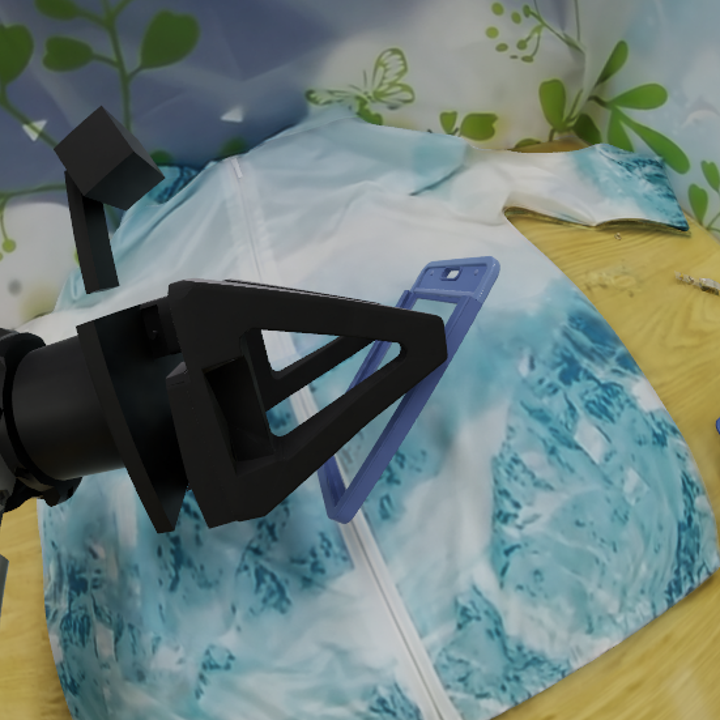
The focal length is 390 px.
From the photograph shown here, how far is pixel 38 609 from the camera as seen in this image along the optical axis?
0.611 feet

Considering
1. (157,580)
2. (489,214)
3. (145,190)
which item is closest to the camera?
(145,190)

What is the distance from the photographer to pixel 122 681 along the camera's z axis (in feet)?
0.490

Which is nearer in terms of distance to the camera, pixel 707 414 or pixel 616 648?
pixel 616 648

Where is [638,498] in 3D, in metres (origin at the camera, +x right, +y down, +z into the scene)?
(0.168, 0.081, 0.182)

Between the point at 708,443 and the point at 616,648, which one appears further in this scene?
the point at 708,443

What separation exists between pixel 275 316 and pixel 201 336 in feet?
0.062

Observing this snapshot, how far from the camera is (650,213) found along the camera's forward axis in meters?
0.336

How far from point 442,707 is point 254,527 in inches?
5.97

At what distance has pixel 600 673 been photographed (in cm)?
13.7

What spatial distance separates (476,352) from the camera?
0.872 feet

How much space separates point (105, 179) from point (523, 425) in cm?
24.9

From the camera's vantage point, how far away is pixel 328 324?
0.337ft

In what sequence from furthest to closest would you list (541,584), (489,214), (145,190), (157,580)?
(489,214)
(157,580)
(541,584)
(145,190)

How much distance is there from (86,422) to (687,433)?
13.66 inches

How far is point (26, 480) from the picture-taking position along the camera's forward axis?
0.107 metres

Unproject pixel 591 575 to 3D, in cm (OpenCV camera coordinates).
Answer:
(12.8, 11.6, 16.4)

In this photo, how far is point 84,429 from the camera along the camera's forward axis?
107 millimetres

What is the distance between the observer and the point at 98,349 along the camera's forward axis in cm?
8.3

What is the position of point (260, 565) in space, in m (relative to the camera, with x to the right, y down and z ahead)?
(-0.057, 0.118, 0.198)

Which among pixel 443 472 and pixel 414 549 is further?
pixel 443 472

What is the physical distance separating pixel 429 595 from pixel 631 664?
13.7 cm

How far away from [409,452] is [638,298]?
0.252m
